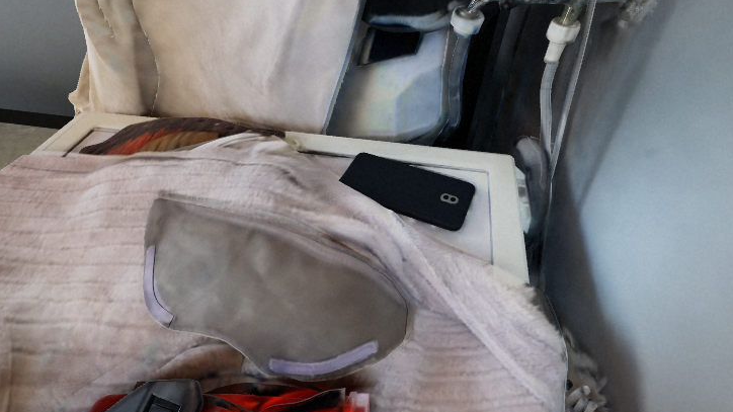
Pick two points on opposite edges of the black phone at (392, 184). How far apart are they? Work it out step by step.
True size ~ 14.9 cm
Opposite edges: (346, 169), (468, 209)
Size in pixels = sqrt((468 - 346)**2 + (209 - 169)**2) = 128 px
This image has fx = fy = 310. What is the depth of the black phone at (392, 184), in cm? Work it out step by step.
Distance from the camera = focal length * true size / size in pixels = 310 * 14.9 / 128 = 36.1 cm
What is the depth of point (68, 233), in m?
0.317
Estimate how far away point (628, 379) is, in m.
0.263
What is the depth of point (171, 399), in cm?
19.4
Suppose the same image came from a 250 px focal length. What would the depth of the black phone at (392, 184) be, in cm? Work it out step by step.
Distance from the camera = focal length * true size / size in pixels = 250 * 14.9 / 128 = 29.1 cm
